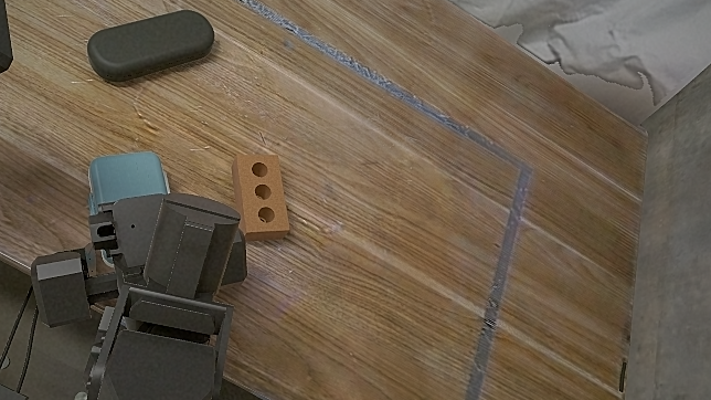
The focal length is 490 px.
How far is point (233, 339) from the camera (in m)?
0.537
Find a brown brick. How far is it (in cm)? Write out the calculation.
Location: (264, 180)
Edge pixels: (254, 154), (266, 239)
Size in the image = √((266 - 254)² + (239 - 154)²) = 86 px
True size ≈ 10.3 cm
Depth = focal length × true size / size in the image = 490 × 10.3 / 86 = 58.7 cm
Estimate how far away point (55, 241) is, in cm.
51.5
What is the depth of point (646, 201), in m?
0.896
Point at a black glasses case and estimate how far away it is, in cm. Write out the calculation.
Location: (146, 56)
Edge pixels: (89, 61), (214, 30)
Size in the image = √((214 - 89)² + (61 - 30)²) = 129 px
True size ≈ 16.0 cm
Depth = focal length × true size / size in the image = 490 × 16.0 / 129 = 60.8 cm
